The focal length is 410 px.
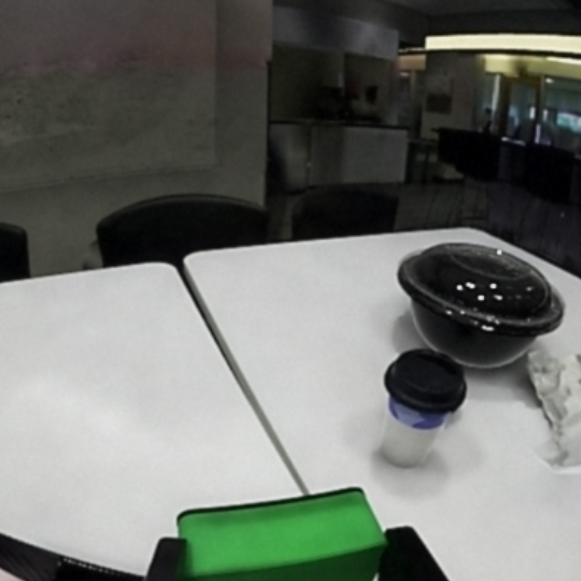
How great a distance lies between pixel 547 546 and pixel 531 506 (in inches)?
1.96

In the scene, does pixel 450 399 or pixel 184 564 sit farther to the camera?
pixel 450 399

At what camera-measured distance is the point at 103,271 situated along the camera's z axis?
0.762 metres

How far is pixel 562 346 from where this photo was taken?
0.595 m

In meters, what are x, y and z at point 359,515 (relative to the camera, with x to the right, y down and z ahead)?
(0.020, 0.060, 0.097)

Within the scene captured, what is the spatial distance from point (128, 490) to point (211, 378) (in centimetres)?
18.9

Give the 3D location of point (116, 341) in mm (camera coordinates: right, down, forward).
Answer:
(-247, 76, 543)

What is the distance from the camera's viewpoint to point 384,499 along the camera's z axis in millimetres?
342

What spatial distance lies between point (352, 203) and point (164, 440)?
1.036 metres

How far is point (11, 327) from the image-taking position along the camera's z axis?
0.543m

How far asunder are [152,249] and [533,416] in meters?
0.961

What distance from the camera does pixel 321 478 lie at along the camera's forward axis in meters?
0.363

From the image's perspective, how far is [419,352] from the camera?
0.376m

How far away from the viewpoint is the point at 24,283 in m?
0.688

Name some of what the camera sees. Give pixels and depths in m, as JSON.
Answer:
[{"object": "lidded black bowl", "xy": [496, 305], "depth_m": 0.462}, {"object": "crumpled whitish sheet", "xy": [580, 444], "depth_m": 0.391}, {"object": "black lidded container", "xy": [474, 339], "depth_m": 0.489}, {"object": "green eraser", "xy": [324, 572], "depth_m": 0.090}, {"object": "paper cup", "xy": [396, 444], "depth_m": 0.366}]

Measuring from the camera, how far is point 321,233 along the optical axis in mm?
1235

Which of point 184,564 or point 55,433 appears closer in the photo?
point 184,564

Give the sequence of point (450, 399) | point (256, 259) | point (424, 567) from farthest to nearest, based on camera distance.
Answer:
point (256, 259), point (450, 399), point (424, 567)
